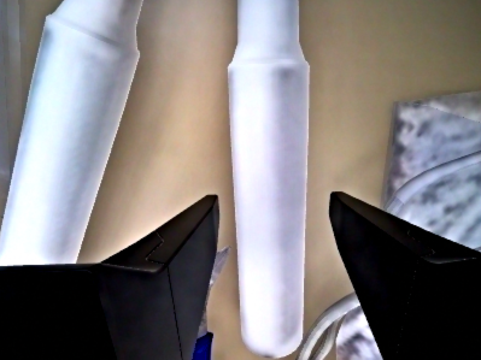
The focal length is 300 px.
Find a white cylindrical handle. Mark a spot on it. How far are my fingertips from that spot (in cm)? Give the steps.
Where the fingertips would meet: pixel (274, 206), depth ≈ 11.4 cm
White cylindrical handle: pixel (273, 66), depth ≈ 10.1 cm
Forward = object depth - fingertip depth = 10.1 - 11.4 = -1.3 cm
Right of the fingertips ≈ -0.1 cm
Down from the fingertips ≈ -4.9 cm
Total distance = sqrt(forward^2 + right^2 + down^2) = sqrt((-1.3)^2 + (-0.1)^2 + (-4.9)^2) = 5.1 cm
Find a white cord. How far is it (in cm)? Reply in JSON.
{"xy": [456, 164], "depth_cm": 12.3}
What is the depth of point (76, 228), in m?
0.124
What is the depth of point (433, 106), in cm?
13.1
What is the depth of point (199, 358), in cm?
14.5
